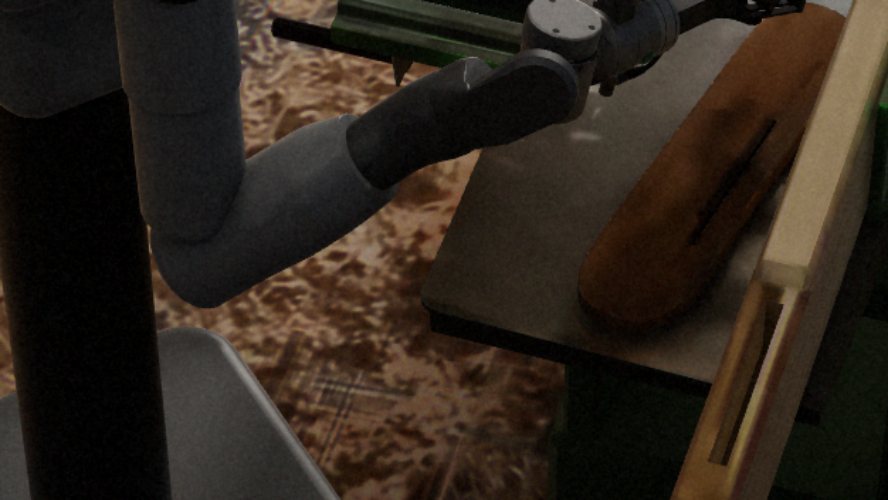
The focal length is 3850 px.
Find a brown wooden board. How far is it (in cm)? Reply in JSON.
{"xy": [712, 158], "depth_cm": 306.9}
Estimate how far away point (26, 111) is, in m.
3.075
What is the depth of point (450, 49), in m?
3.232
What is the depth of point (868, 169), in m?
3.014
